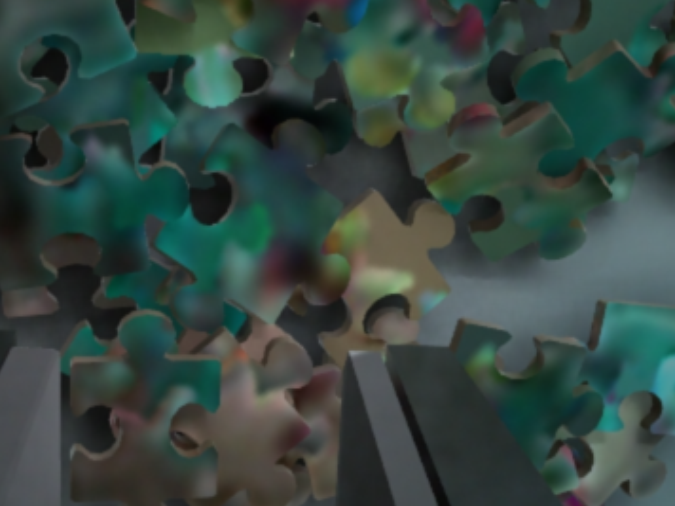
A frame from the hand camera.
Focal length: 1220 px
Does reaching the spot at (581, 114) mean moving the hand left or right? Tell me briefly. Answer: Right!
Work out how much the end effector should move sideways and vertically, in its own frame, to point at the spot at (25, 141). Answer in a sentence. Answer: It's 0.015 metres to the left and 0.016 metres up in the gripper's frame.
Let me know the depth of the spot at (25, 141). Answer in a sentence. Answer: The depth is 0.101 metres.
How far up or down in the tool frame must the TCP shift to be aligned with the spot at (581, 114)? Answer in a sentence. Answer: You'd move 0.016 metres up.
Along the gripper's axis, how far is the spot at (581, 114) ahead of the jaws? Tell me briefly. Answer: About 0.037 metres along the axis.
